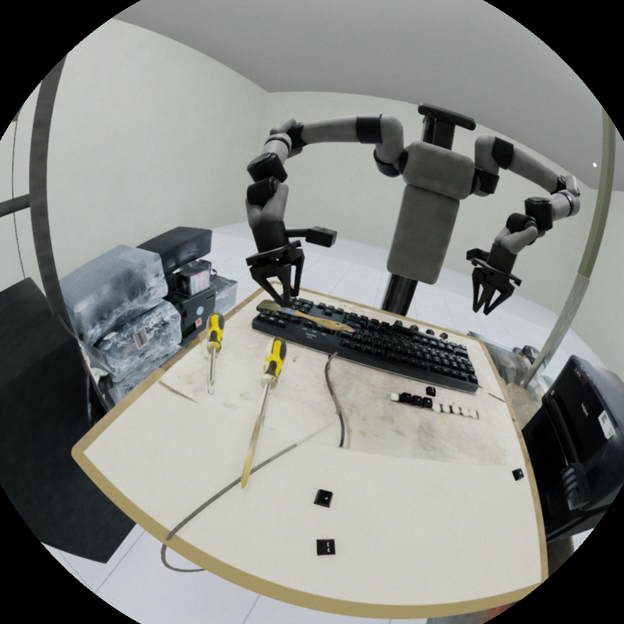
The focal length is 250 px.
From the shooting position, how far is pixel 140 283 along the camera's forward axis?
75.3 cm

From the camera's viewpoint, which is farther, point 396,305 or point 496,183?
point 396,305

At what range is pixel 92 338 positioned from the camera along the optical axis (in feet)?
1.899

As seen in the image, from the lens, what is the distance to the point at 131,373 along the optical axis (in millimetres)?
769

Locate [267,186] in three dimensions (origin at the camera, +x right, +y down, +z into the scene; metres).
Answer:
(-0.075, -0.208, 0.368)

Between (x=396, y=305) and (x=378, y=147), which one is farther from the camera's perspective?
(x=396, y=305)

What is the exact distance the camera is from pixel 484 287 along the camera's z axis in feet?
1.257

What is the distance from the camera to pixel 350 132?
506 mm

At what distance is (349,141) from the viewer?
53.8 cm

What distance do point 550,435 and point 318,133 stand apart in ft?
3.572

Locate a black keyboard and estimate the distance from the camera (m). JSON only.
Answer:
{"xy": [368, 336], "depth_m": 0.443}

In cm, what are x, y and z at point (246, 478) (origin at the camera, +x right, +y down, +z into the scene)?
(-6.3, 16.0, 19.3)

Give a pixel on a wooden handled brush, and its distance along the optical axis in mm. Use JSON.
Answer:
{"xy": [265, 304], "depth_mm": 461}

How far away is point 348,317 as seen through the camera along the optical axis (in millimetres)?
493

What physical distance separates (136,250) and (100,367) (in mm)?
510

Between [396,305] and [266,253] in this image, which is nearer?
[266,253]

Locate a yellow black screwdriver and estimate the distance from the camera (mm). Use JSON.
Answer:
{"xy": [275, 361], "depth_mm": 339}

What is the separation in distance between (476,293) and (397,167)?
1.399 ft

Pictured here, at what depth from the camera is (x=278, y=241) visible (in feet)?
1.257

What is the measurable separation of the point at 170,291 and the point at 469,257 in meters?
1.188
